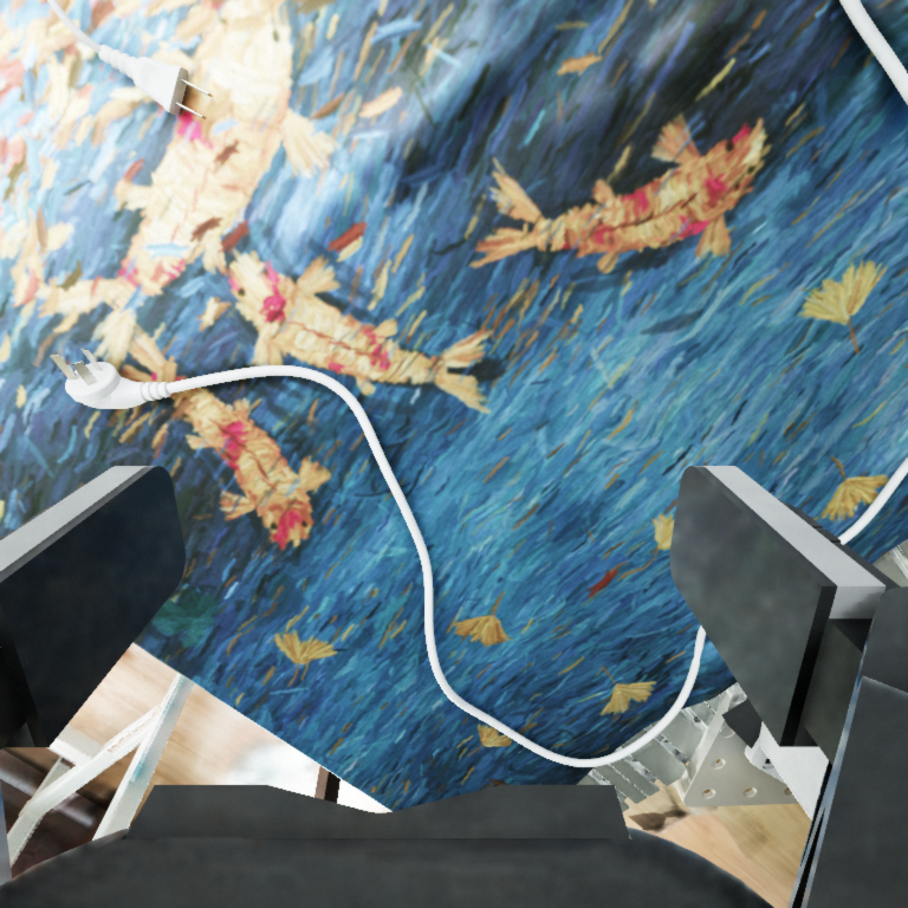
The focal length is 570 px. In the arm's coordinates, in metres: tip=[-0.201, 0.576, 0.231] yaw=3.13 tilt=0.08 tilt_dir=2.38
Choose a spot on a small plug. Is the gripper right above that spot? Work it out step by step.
Small plug: pixel (166, 88)
Where the gripper would land: (420, 284)
Error right in the image ≈ -0.141 m
Error up in the image ≈ 0.109 m
Image right, in the arm's axes = (cos(yaw), sin(yaw)) = (cos(3.13), sin(3.13)) = (-1.000, 0.012)
Image up, in the arm's axes = (-sin(yaw), cos(yaw)) = (-0.012, -1.000)
Move = error right × image right + error up × image up = -0.141 × (-1.000, 0.012) + 0.109 × (-0.012, -1.000) = (0.140, -0.111) m
Target = tip + move = (-0.201, 0.576) + (0.140, -0.111) = (-0.061, 0.465) m
Length of the move = √(0.140² + (-0.111)²) = 0.179 m
Lined up (within 0.02 m)? 0.179 ≥ 0.02, so no
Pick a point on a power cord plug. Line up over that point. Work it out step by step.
Power cord plug: pixel (96, 377)
Where the gripper would land: (420, 284)
Error right in the image ≈ -0.217 m
Error up in the image ≈ -0.057 m
Image right, in the arm's axes = (cos(yaw), sin(yaw)) = (cos(3.13), sin(3.13)) = (-1.000, 0.012)
Image up, in the arm's axes = (-sin(yaw), cos(yaw)) = (-0.012, -1.000)
Move = error right × image right + error up × image up = -0.217 × (-1.000, 0.012) + (-0.057) × (-0.012, -1.000) = (0.218, 0.054) m
Target = tip + move = (-0.201, 0.576) + (0.218, 0.054) = (0.017, 0.630) m
Length of the move = √(0.218² + 0.054²) = 0.225 m
Already lined up (within 0.02 m)? 0.225 ≥ 0.02, so no
